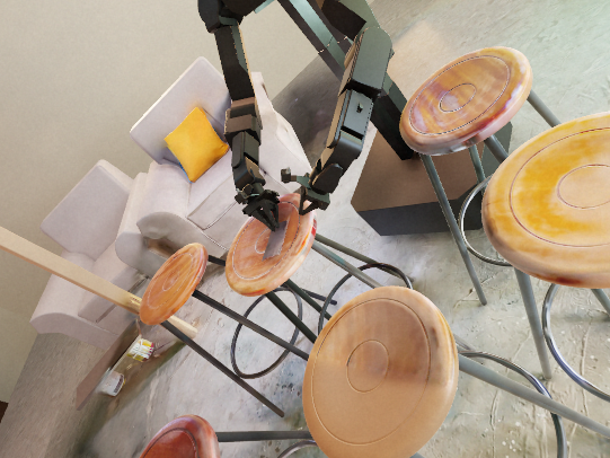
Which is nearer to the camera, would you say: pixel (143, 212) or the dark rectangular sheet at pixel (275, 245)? the dark rectangular sheet at pixel (275, 245)
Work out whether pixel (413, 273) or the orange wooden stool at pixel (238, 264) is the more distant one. pixel (413, 273)
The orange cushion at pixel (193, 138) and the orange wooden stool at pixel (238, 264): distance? 1.78 meters
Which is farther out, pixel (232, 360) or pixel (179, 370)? pixel (179, 370)
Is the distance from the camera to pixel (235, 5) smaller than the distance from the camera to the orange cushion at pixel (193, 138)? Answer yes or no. yes
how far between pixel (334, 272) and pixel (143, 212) 1.26 meters
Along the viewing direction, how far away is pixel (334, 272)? 2.03 meters
